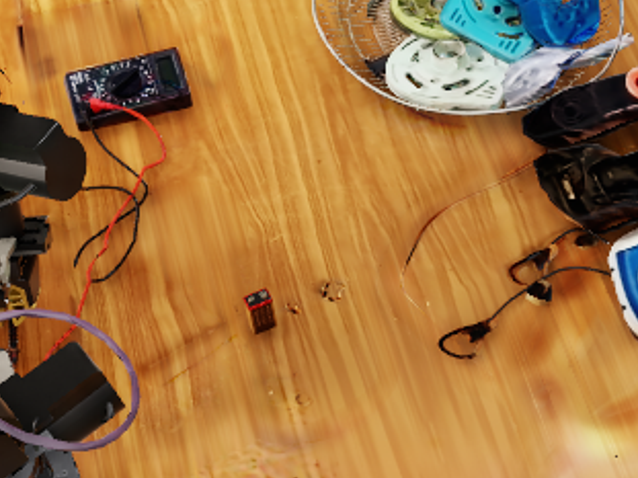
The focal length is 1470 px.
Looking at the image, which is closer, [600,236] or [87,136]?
[600,236]

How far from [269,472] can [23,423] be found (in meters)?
0.288

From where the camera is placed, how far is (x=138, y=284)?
1.442 meters

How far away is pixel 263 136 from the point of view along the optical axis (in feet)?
5.074

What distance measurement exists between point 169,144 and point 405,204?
0.262 meters

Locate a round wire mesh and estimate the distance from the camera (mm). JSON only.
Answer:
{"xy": [522, 78], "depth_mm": 1509}

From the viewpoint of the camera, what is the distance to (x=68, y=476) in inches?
47.63

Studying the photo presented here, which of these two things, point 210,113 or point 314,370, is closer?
point 314,370

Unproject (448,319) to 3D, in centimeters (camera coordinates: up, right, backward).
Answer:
(-7.6, 12.2, -138.7)

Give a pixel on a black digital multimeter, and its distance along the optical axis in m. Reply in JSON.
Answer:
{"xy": [130, 76], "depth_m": 1.570}

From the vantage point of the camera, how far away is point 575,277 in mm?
1405

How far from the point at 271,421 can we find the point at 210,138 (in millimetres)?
351

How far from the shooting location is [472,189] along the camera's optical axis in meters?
1.482

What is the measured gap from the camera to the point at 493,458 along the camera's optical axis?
1.296 metres

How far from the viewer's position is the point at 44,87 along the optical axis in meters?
1.609

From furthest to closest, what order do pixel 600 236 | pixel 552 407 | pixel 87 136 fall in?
pixel 87 136, pixel 600 236, pixel 552 407

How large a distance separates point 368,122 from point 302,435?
0.380 m

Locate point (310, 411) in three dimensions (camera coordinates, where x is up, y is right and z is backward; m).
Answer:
(-0.157, -0.007, -1.341)

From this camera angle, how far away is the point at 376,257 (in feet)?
4.716

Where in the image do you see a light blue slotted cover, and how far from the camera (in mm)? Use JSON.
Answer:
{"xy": [499, 3], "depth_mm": 1541}
